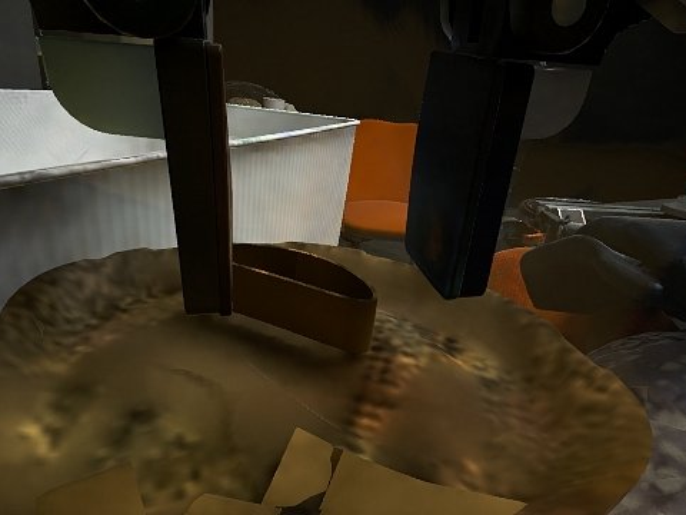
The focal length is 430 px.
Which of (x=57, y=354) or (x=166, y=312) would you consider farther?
(x=166, y=312)

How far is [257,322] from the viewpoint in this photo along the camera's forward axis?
4.49 inches

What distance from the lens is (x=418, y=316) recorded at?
125 mm

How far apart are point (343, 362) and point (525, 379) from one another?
41 millimetres

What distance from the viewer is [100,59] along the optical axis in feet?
0.162

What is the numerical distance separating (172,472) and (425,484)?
40mm

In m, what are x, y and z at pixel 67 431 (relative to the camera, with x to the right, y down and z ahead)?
(-0.047, 0.030, 0.075)

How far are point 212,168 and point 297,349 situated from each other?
6.0 cm

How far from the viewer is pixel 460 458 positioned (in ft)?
0.254

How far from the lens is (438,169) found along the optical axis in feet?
0.241

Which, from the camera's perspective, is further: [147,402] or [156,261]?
[156,261]

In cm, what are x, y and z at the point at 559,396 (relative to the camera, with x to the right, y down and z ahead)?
(4.5, 2.9, 9.0)

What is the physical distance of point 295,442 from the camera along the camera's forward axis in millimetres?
75

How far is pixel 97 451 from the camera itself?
0.236 feet

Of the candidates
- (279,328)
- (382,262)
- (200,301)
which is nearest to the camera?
(200,301)

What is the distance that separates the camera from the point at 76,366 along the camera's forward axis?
9.0cm

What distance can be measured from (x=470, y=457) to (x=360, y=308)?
1.42 inches
